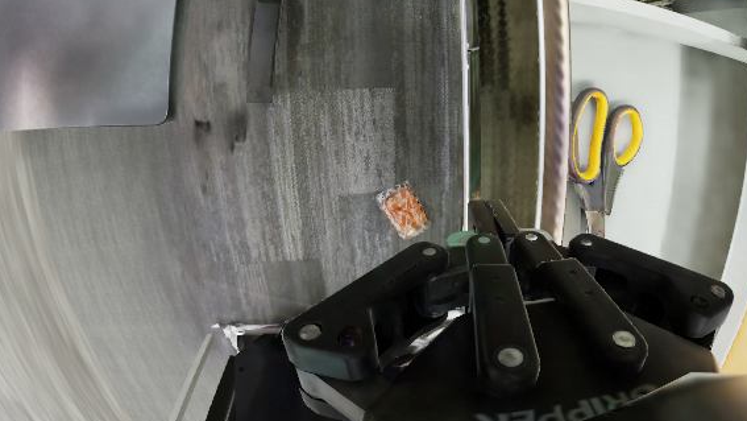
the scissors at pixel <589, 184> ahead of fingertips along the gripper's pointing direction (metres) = 0.093
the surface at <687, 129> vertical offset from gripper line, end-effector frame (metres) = up by 0.029
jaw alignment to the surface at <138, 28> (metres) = left by 0.237 / up by 0.115
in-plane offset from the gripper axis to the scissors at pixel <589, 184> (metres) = right by 0.102 / down by 0.014
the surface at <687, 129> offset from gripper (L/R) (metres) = right by 0.223
